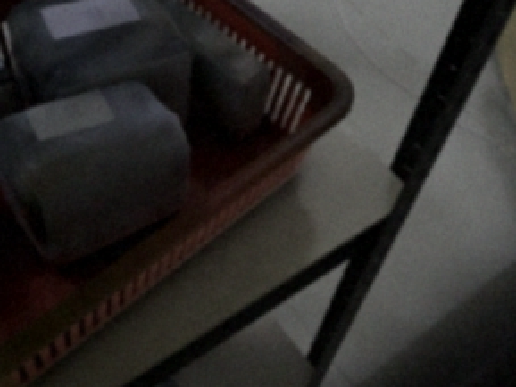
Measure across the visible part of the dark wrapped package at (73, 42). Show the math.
Physical size ~ 12.8 cm
Edge pixels: (9, 34), (192, 57)
Size in the image = sqrt((192 - 9)**2 + (57 - 34)**2) = 184 px
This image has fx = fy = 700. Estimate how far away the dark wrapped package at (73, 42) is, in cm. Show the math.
Distance from the camera = focal length * physical size / size in the image = 700 * 12.8 / 184 = 48.7 cm
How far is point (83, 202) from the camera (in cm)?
43.3
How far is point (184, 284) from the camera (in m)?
0.496
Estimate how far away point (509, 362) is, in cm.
115.1
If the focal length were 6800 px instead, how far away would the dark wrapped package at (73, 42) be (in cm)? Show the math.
Distance from the camera = focal length * physical size / size in the image = 6800 * 12.8 / 184 = 473.0 cm
